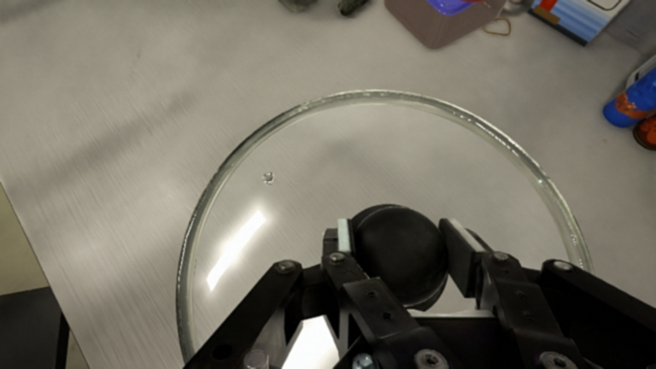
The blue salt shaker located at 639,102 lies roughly 405 millimeters from the fingertips.
